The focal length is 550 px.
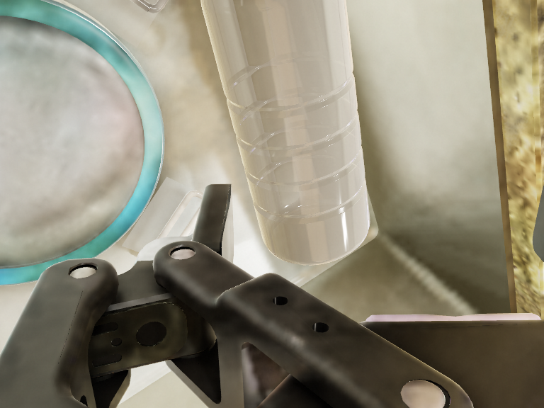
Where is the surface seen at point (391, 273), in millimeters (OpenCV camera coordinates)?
(84, 49, 385)

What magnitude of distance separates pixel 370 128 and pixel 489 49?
13.0 cm

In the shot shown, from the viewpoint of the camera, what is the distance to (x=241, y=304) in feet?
0.282

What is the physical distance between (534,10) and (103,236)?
23.1 centimetres

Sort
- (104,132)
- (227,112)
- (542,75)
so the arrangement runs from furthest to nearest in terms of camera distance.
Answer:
(227,112) → (104,132) → (542,75)

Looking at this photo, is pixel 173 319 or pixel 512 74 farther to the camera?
pixel 512 74

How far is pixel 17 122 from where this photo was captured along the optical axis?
10.12 inches

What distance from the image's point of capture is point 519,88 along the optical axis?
7.88 inches

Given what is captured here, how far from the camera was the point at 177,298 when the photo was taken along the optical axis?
0.107 meters

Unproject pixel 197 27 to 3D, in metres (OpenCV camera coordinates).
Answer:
(-0.039, -0.093, 0.289)

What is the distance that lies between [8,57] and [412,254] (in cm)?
27.2

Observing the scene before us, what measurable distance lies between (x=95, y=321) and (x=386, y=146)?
25.1cm

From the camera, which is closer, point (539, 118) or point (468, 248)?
point (539, 118)

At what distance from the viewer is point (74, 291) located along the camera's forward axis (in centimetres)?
9.7

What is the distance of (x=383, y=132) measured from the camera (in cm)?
31.5

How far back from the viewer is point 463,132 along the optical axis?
242 millimetres

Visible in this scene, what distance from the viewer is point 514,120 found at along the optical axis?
8.35 inches

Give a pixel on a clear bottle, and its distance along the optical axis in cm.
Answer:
[264,57], 24.8 cm
